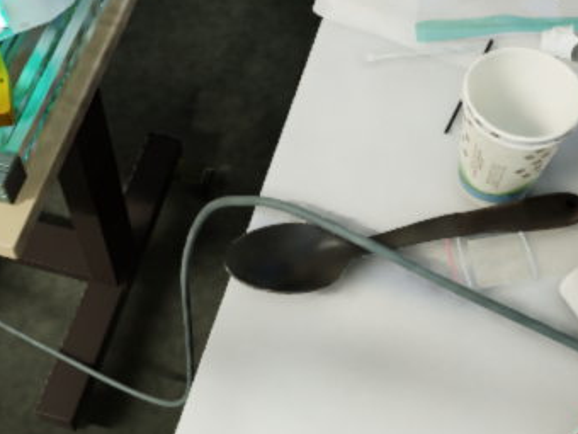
point (80, 341)/the black spoon at (260, 249) closer to camera: The black spoon at (260, 249)
the paper cup at (521, 104) distance from viewpoint: 0.77 m
depth difference (point (283, 41) farther than the paper cups at (487, 176)): 1.28 m
depth at point (294, 39): 2.03 m
lens-to-point (26, 271) distance: 1.72 m
point (77, 356) distance to camera: 1.51 m
